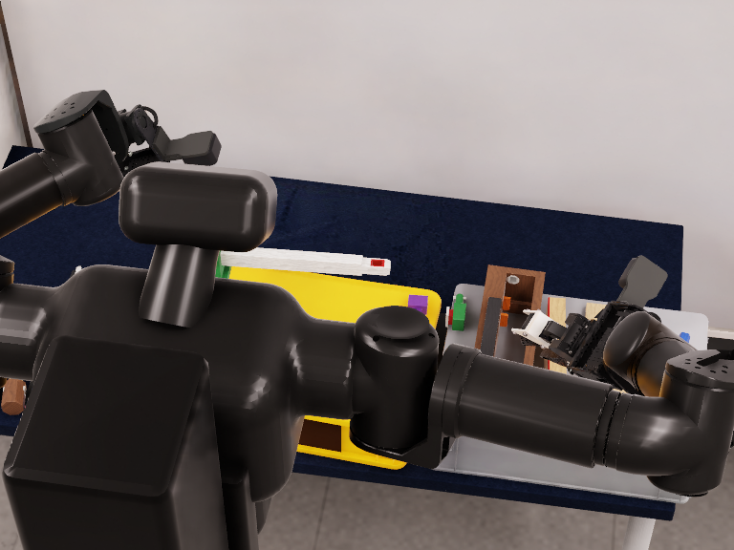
the depth at the surface at (598,516)? Answer: 3.23 meters
Of the surface at (238,158) and the surface at (499,451), which is a longer way from the camera? Answer: the surface at (238,158)
Depth to the green block at pixel (451,317), please. Answer: 2.40 meters
quick check: the surface at (529,221) or the stretcher beam at pixel (337,267) closer to cam? Answer: the stretcher beam at pixel (337,267)
